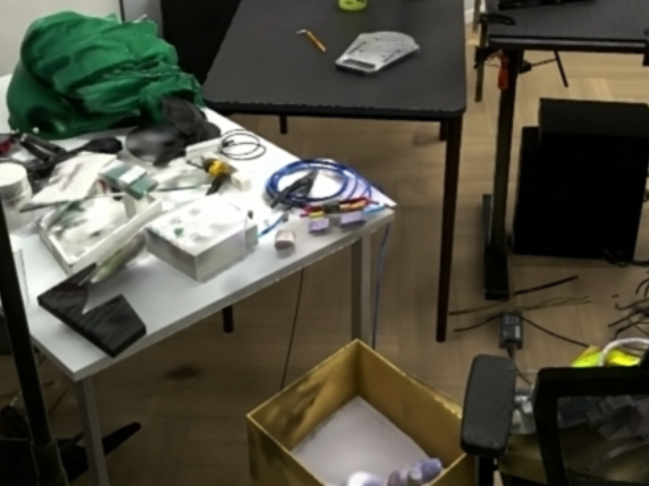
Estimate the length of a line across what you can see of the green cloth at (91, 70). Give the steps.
Real size ~ 42.6 cm
Edges: (9, 84), (176, 56)
Size in the image = sqrt((176 - 9)**2 + (84 - 56)**2) = 169 px
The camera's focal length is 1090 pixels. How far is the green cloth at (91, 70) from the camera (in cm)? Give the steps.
Distance from the camera = focal length * real size / size in the image = 1090 * 42.6 / 169 = 274.8 cm
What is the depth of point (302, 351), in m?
3.138
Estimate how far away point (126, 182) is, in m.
2.243
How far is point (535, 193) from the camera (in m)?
3.443
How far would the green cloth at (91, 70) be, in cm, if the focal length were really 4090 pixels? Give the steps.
Distance from the camera = focal length * real size / size in the image = 4090 * 42.6 / 169 = 1031.0 cm
